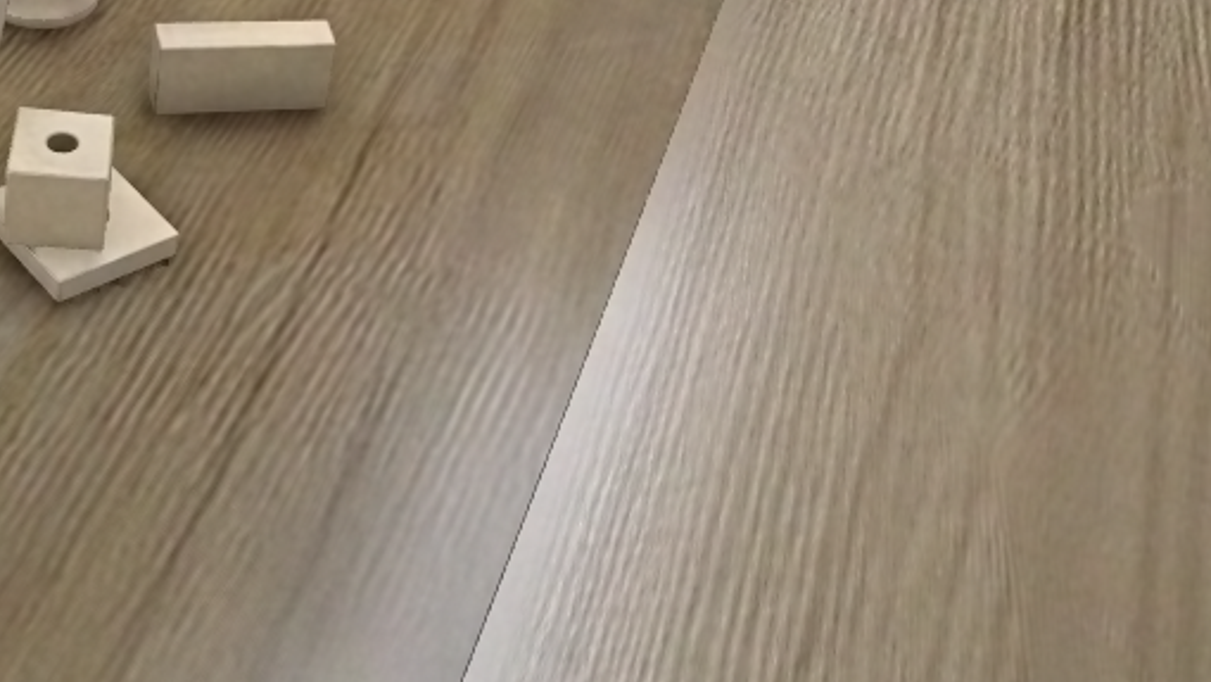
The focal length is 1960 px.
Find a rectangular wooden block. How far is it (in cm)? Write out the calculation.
Location: (305, 62)
Edge pixels: (149, 67), (332, 67)
Apparent size = 332 − 149 = 183 px
Real size ≈ 6.2 cm
Depth = focal length × real size / apparent size = 1960 × 6.2 / 183 = 66.4 cm
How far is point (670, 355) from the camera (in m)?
0.446
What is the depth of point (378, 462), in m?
0.578
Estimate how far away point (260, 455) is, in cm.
57.0
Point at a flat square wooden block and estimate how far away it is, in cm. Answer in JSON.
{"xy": [131, 222], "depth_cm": 61.8}
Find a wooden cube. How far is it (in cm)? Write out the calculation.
Location: (48, 148)
Edge pixels: (53, 246), (64, 111)
Apparent size = √((64 − 53)² + (246 − 111)²) = 135 px
Real size ≈ 4.2 cm
Depth = focal length × real size / apparent size = 1960 × 4.2 / 135 = 61.0 cm
